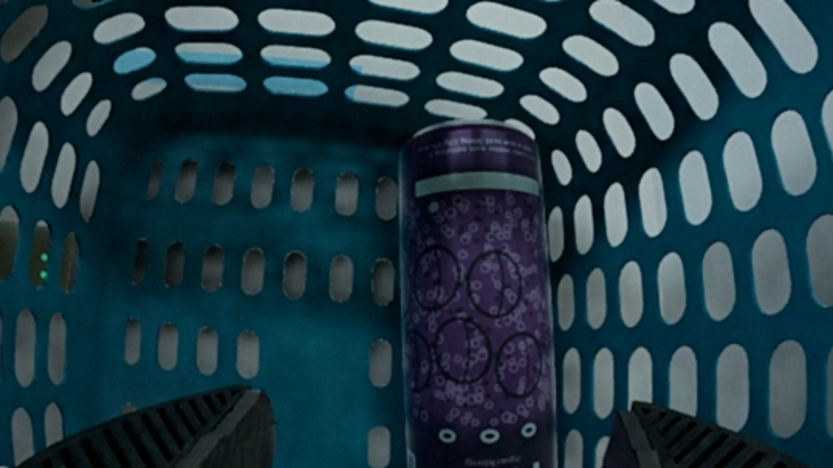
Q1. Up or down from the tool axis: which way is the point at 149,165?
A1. Up.

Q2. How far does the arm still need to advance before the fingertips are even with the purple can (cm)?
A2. 3.9 centimeters.

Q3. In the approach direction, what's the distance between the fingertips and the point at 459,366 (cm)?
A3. 3.8 centimeters.

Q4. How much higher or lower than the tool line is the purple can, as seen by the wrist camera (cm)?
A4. Up 0.5 centimeters.

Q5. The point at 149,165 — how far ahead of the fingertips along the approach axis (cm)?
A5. 7.5 centimeters.

